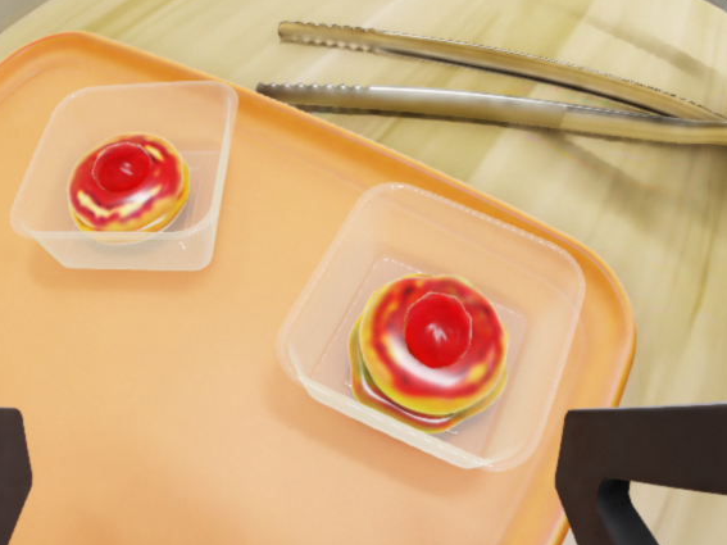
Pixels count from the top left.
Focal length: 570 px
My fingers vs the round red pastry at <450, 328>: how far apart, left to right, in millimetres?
40 mm right.
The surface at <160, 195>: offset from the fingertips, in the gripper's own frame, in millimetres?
44 mm left, then 40 mm up, then 102 mm forward.
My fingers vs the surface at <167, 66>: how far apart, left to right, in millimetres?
55 mm left.
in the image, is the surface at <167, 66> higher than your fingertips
Yes.
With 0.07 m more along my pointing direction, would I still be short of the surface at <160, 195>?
Yes.
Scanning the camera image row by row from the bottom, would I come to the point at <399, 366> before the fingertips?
No.
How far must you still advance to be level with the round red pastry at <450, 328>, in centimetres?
5.8 cm.
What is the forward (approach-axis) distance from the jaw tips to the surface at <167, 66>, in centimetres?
15.7 cm.
